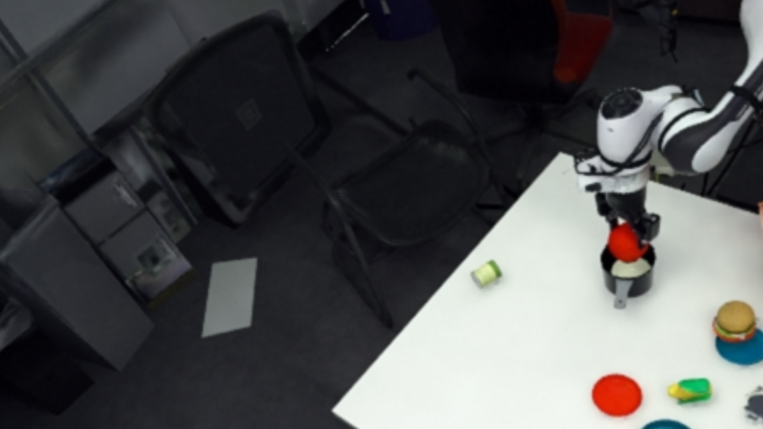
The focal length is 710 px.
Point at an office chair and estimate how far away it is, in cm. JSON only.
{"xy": [543, 58], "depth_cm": 243.4}
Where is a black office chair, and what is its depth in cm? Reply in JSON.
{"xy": [251, 110], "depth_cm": 271.8}
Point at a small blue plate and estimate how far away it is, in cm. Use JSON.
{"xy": [753, 345], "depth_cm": 141.1}
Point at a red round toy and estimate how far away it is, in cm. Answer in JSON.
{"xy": [620, 237], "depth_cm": 144.2}
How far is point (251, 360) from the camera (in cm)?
273.9
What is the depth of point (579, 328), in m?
1.542
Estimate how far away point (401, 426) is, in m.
1.504
